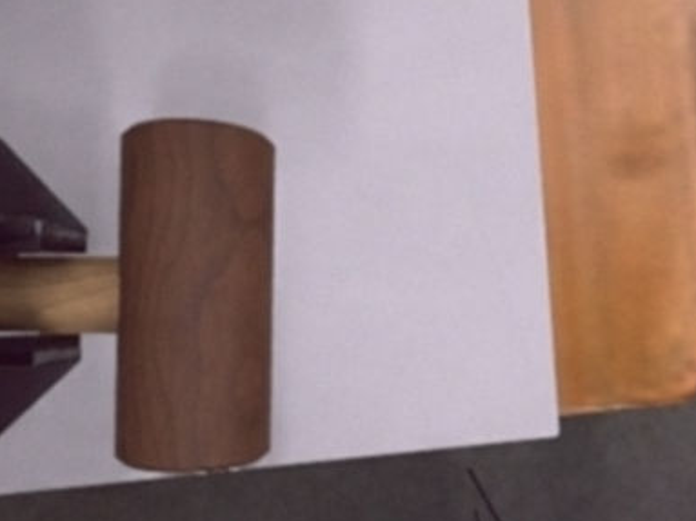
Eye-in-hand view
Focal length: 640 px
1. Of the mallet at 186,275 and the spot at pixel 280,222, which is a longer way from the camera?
the spot at pixel 280,222
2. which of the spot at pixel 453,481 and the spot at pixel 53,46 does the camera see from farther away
the spot at pixel 453,481
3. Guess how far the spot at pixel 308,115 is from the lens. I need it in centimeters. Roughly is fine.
22 centimeters
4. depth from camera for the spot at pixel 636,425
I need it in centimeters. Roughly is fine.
84 centimeters
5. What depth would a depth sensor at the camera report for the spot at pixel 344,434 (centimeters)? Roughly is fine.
22 centimeters
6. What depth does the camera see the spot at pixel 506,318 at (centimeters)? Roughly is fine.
22 centimeters
